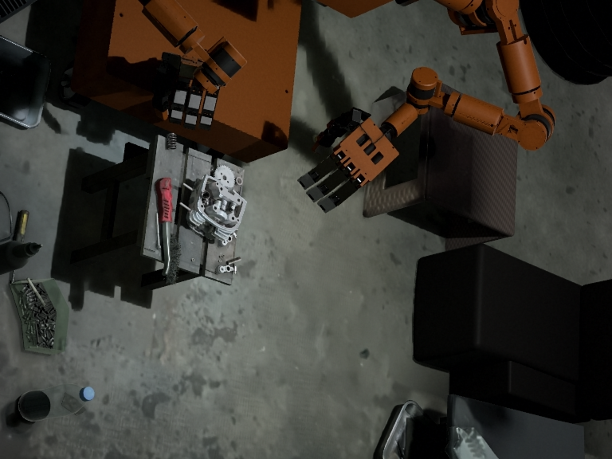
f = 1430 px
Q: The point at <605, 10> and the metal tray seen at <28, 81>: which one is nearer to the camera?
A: the metal tray seen at <28, 81>
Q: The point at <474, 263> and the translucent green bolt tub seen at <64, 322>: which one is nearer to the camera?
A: the translucent green bolt tub seen at <64, 322>
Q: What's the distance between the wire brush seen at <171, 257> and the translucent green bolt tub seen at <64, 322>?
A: Approximately 0.34m.
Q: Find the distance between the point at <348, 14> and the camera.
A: It's about 3.46m away.
